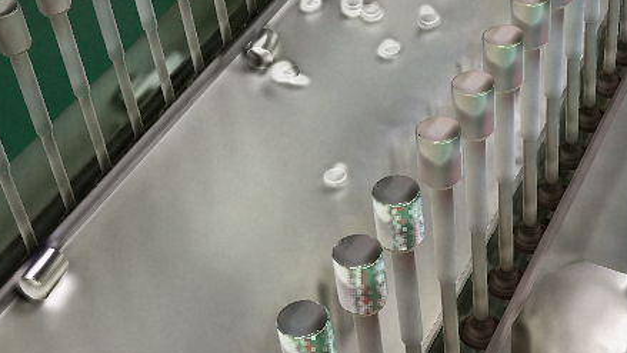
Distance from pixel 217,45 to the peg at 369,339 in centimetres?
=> Approx. 59 centimetres
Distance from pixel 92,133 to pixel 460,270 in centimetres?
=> Approx. 33 centimetres
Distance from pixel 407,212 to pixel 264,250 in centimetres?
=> Approx. 30 centimetres
